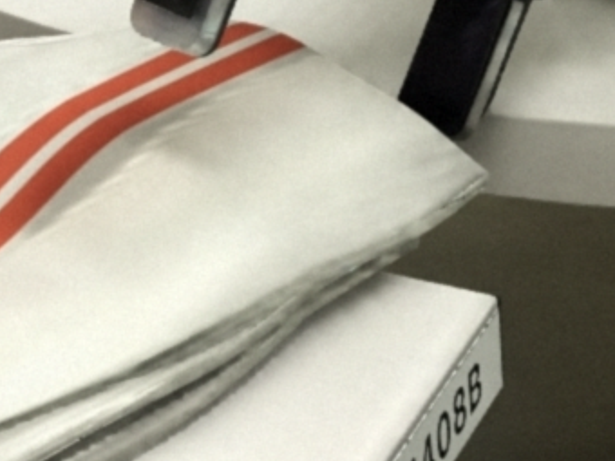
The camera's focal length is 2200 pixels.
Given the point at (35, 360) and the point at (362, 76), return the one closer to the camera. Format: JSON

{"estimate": "point at (35, 360)"}

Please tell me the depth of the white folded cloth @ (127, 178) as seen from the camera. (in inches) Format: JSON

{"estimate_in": 19.5}

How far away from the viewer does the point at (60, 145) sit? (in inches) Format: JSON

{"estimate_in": 19.9}

